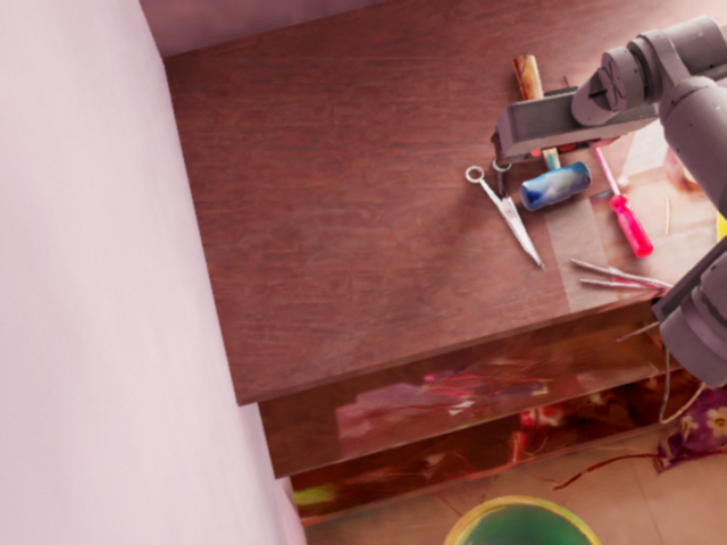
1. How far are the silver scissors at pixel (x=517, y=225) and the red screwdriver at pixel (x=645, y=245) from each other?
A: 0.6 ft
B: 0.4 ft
A
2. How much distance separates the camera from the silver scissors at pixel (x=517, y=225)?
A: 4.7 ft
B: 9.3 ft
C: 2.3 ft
A
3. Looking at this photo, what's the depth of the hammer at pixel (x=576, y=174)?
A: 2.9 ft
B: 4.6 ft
B
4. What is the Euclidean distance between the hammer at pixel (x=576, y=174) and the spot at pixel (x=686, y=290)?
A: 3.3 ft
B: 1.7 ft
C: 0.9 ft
B
